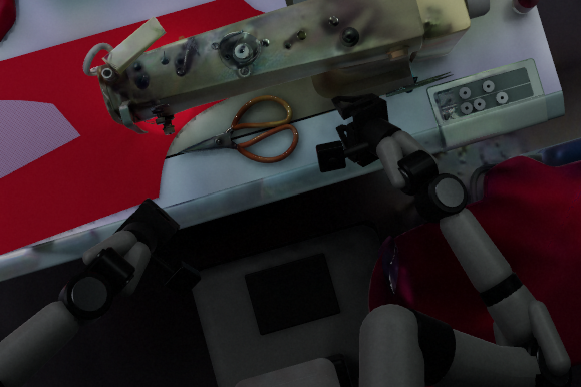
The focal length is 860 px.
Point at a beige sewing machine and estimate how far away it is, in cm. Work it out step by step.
Pixel: (322, 60)
Edges: (105, 103), (464, 1)
Span in the image = sqrt((464 - 105)^2 + (103 - 1)^2) = 373 px
True span ≈ 55.7 cm
Depth = focal length * true span / span in the image = 860 * 55.7 / 373 = 128.4 cm
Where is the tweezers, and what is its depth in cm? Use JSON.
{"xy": [420, 82], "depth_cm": 150.8}
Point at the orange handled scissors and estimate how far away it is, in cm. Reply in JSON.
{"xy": [213, 143], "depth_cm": 150.3}
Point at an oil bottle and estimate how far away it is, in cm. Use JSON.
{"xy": [522, 3], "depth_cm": 146.4}
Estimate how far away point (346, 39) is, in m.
1.263
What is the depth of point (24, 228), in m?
1.503
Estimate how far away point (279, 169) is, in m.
1.506
